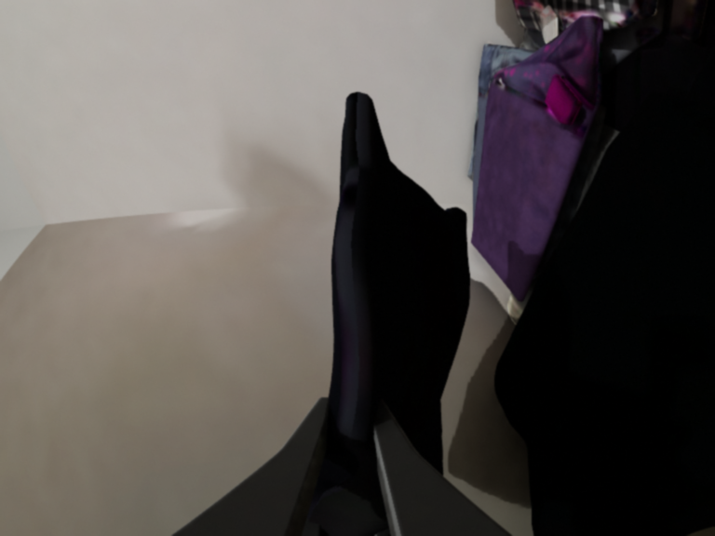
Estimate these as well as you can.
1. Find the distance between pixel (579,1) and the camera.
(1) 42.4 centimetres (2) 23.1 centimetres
(2)
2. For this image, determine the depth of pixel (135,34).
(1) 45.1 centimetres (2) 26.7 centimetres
(1)
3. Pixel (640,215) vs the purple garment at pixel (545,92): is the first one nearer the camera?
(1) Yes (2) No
(1)
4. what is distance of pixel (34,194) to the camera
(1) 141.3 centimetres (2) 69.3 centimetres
(2)
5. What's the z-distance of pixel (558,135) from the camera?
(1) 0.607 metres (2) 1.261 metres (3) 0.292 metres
(3)
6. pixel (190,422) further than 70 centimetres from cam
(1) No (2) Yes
(1)
